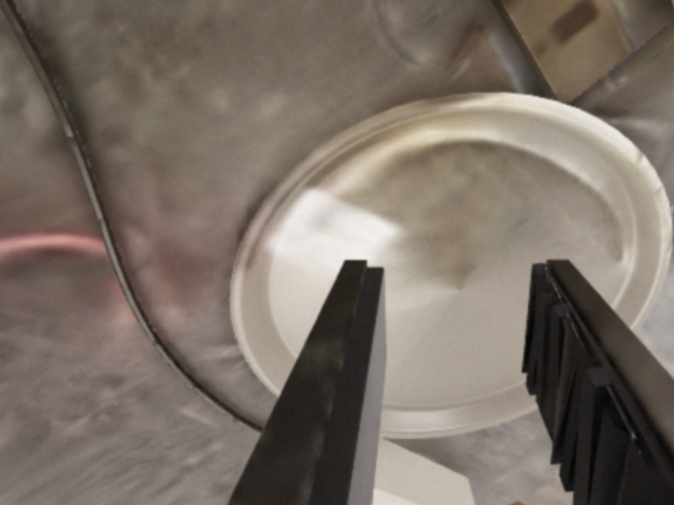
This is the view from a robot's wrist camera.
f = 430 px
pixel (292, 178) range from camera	19.7 centimeters
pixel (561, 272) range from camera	6.3 centimeters
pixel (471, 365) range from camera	30.5 centimeters
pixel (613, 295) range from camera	27.0 centimeters
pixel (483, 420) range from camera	32.3 centimeters
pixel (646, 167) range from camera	19.5 centimeters
